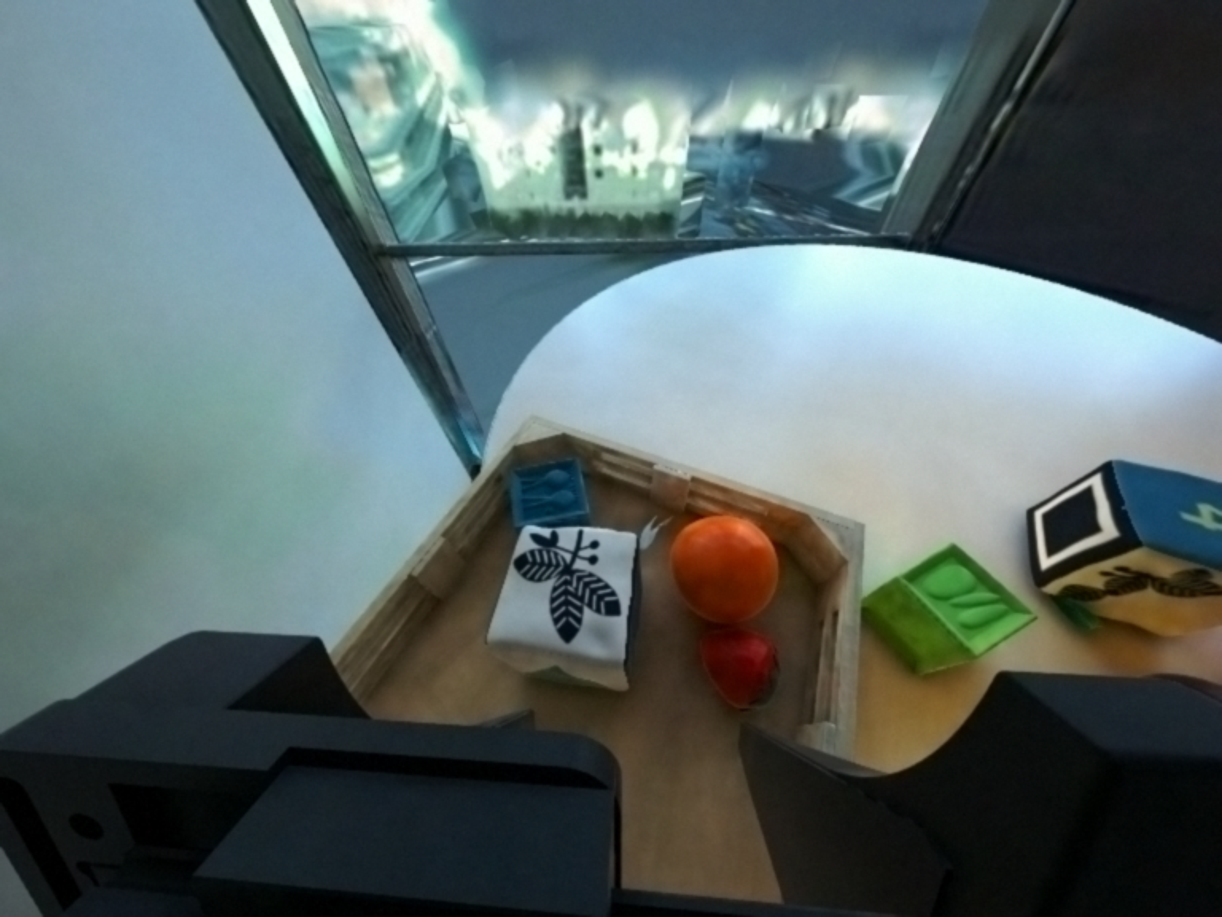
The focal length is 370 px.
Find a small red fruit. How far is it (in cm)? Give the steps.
Position in the image: (739, 650)
Edge pixels: (709, 675), (779, 661)
Apparent span = sqrt((779 - 709)**2 + (675 - 661)**2) = 71 px
Physical span ~ 4.3 cm
Distance = focal length * physical span / apparent span = 370 * 4.3 / 71 = 22.4 cm
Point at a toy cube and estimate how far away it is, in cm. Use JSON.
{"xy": [1133, 548], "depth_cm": 22.9}
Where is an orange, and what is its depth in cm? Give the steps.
Position in the image: (726, 589)
Edge pixels: (671, 569), (778, 569)
Apparent span = 778 - 671 = 107 px
Physical span ~ 6.7 cm
Distance = focal length * physical span / apparent span = 370 * 6.7 / 107 = 23.2 cm
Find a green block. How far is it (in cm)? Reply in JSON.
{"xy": [930, 615], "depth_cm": 23.2}
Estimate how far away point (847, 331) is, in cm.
50.4
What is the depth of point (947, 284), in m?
0.574
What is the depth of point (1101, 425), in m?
0.386
